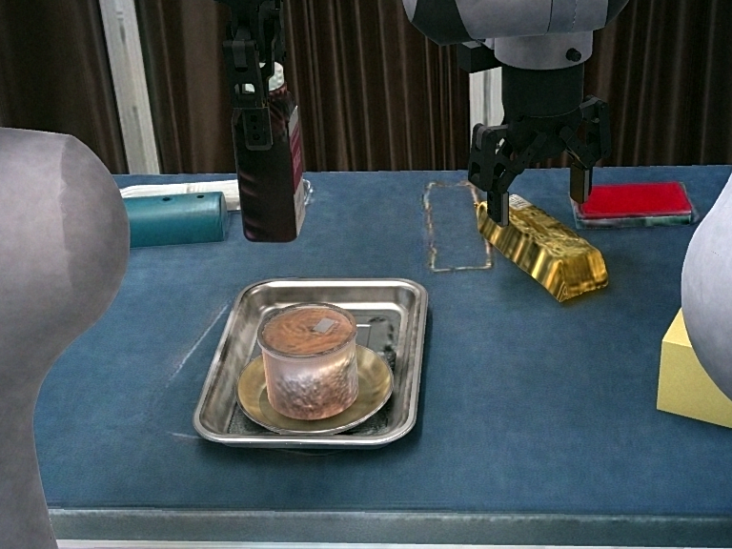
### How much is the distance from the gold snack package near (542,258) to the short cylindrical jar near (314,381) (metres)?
0.293 metres

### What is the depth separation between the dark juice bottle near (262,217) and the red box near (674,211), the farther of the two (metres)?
0.218 metres

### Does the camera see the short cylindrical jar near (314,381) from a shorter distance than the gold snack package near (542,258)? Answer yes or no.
Yes

